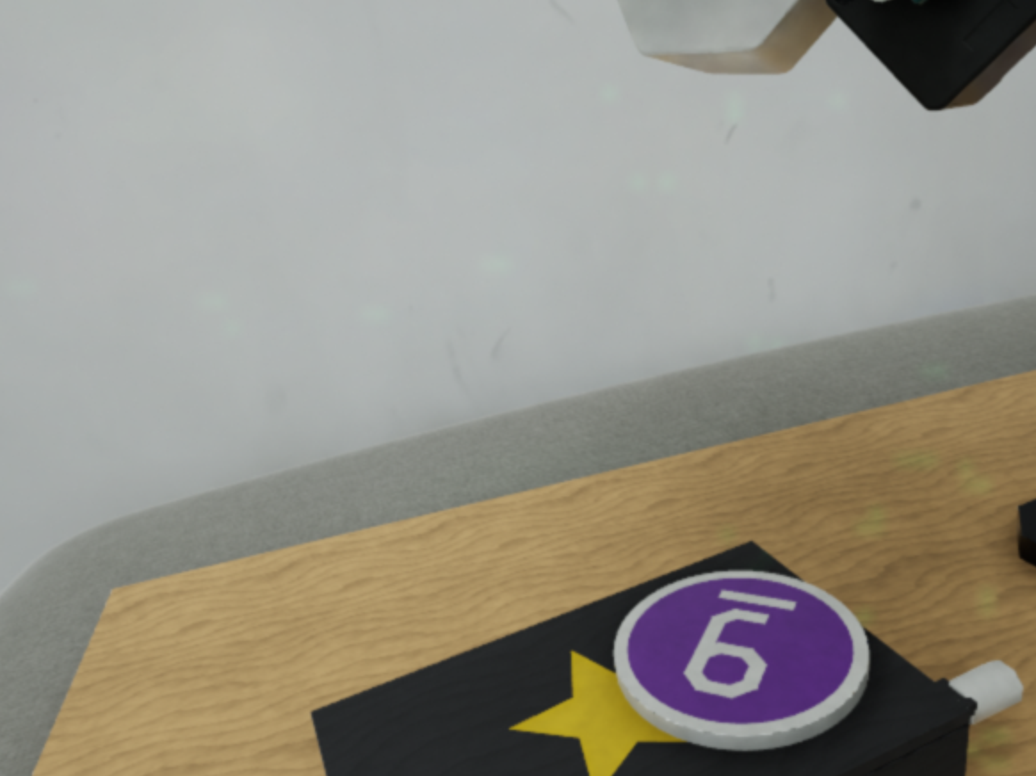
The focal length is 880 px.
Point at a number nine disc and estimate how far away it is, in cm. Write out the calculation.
Position in the image: (803, 645)
Edge pixels: (614, 661), (868, 661)
Size in pixels = 868 - 614 = 254 px
Actual size ~ 6.0 cm
Depth = focal length * actual size / size in pixels = 880 * 6.0 / 254 = 20.8 cm
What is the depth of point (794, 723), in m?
0.193
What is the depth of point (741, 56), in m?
0.171
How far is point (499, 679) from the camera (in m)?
0.228
